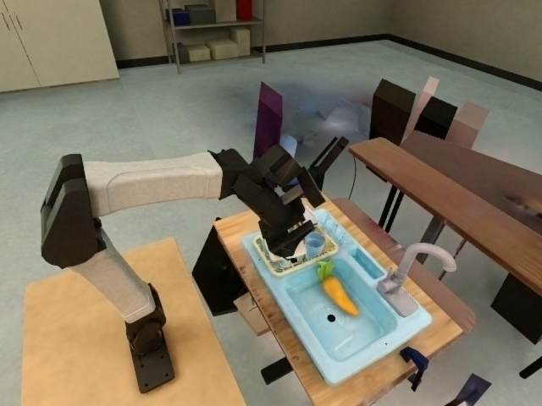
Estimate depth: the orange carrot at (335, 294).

70.7 cm

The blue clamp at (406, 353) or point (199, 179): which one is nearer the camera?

point (199, 179)

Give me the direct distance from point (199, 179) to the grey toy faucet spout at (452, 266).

47.7 cm

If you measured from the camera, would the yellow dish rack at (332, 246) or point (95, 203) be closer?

point (95, 203)

